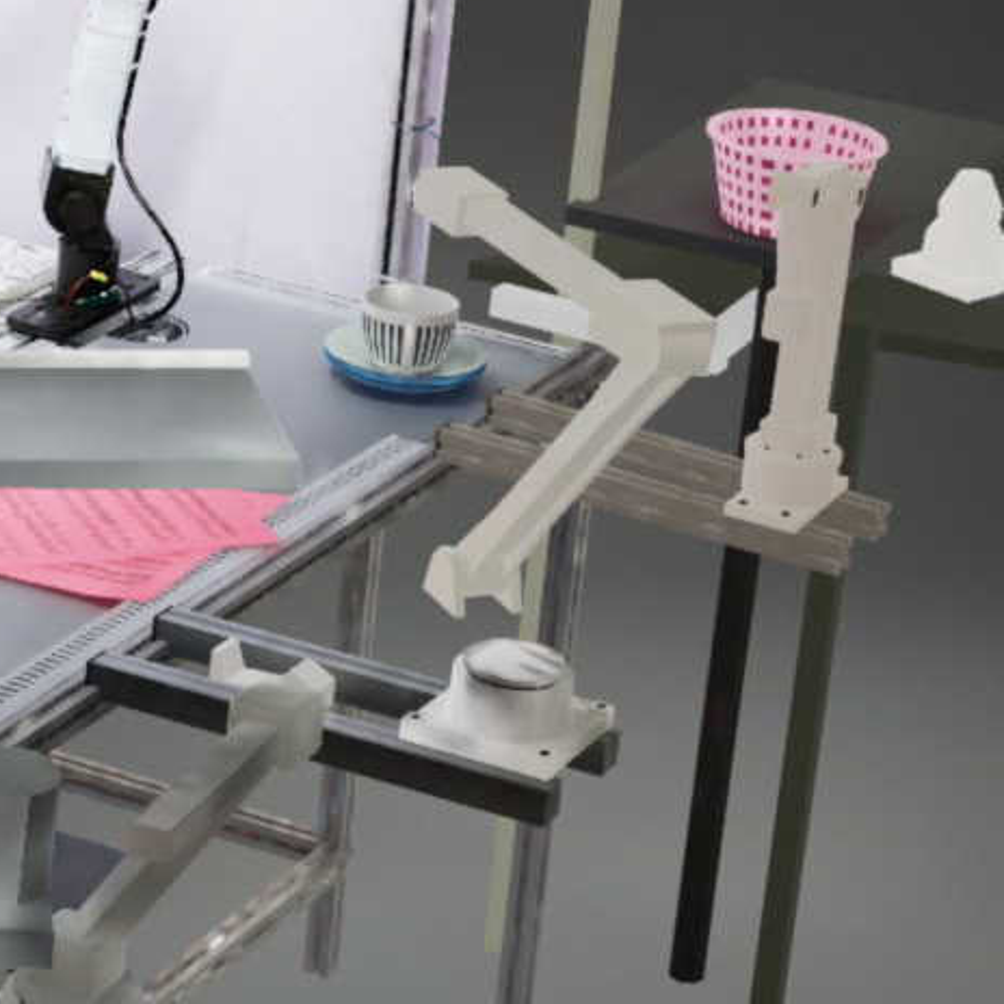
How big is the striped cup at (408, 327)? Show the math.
True size ≈ 9.0 cm
Endpoints: (361, 327), (456, 327)
Apparent size = 456 − 361 = 95 px
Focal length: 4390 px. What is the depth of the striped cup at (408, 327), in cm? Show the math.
Distance from the camera = focal length × true size ÷ apparent size = 4390 × 9.0 ÷ 95 = 415.9 cm
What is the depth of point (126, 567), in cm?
371.0
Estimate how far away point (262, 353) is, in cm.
425.0
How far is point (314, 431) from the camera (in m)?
4.063
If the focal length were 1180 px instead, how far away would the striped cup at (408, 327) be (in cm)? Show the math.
Distance from the camera = focal length × true size ÷ apparent size = 1180 × 9.0 ÷ 95 = 111.8 cm
